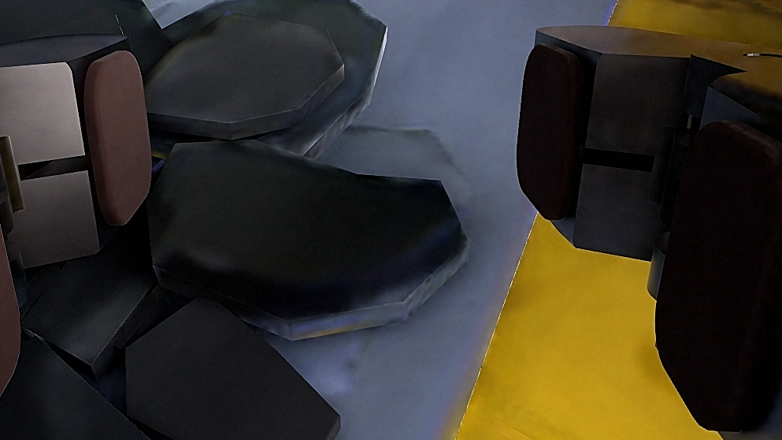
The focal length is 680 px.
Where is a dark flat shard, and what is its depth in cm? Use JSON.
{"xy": [275, 221], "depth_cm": 14.7}
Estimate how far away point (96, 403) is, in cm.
11.5
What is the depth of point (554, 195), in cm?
12.0
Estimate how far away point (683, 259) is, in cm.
7.5
